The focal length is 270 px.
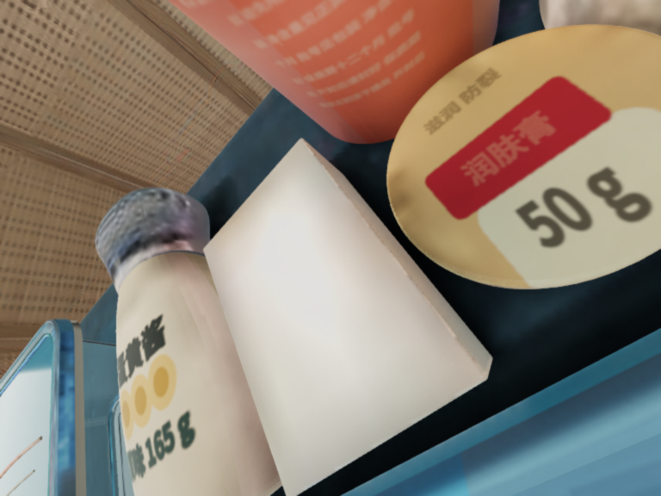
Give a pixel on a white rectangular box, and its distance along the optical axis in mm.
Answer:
(389, 333), 69 mm

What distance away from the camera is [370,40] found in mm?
73

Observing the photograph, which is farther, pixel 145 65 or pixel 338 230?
pixel 145 65

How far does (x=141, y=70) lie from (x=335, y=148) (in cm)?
76.1

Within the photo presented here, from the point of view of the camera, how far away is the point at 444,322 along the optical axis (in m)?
0.063

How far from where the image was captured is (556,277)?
6.3 centimetres

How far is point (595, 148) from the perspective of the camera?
0.064 metres

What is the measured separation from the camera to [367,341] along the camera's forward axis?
72 mm

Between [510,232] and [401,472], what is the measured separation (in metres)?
0.065

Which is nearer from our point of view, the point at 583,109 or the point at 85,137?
the point at 583,109

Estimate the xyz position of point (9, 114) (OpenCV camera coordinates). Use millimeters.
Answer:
(-765, -317, 654)

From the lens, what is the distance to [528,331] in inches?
3.22

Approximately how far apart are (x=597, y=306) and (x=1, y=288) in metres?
0.990

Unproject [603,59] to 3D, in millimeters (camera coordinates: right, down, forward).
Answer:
(67, -46, 67)

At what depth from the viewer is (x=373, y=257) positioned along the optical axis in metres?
0.076

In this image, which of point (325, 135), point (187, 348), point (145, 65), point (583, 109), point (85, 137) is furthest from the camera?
point (85, 137)

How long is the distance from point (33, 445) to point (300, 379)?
0.119 m

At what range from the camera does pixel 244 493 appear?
7.9 cm
